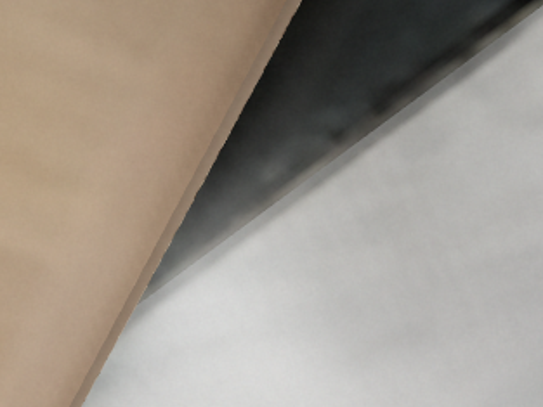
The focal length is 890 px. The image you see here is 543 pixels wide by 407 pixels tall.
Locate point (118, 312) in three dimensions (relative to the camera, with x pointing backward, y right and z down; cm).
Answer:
(-24.5, -4.3, 3.0)

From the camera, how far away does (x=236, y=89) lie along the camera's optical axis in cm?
22.2

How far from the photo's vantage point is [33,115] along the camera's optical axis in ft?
0.715

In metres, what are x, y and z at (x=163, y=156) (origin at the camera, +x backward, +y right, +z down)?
(-0.227, -0.028, -0.012)

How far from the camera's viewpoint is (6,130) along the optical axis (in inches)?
8.61

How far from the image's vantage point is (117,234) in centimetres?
23.5

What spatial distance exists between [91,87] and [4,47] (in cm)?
2.3

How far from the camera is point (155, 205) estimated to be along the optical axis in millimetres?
233

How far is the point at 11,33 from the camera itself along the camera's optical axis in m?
0.209

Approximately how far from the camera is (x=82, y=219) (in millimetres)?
232

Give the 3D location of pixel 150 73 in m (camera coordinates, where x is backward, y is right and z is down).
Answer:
(-0.217, -0.030, -0.032)

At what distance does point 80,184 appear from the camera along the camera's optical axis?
22.7 centimetres

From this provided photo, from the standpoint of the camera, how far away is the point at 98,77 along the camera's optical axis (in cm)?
21.6
